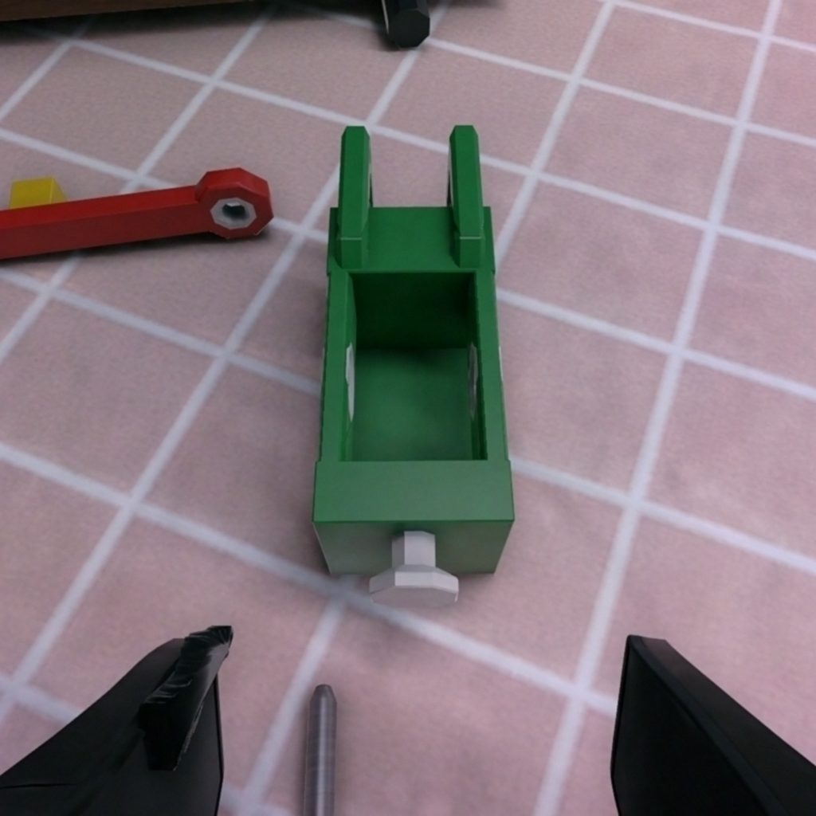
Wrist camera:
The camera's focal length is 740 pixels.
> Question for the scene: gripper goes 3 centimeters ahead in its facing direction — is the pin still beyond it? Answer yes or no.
No
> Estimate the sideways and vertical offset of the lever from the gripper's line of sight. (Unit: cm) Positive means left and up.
[8.8, 5.8]
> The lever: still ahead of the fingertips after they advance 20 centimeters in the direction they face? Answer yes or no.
No
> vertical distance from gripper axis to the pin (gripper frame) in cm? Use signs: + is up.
-3.3
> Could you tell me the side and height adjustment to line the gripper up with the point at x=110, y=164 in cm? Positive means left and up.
[7.9, 6.8]
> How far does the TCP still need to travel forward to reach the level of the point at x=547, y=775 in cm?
2.6
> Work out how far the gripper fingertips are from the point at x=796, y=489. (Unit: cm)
10.1
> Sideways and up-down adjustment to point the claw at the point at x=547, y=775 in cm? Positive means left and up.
[-2.4, -3.6]
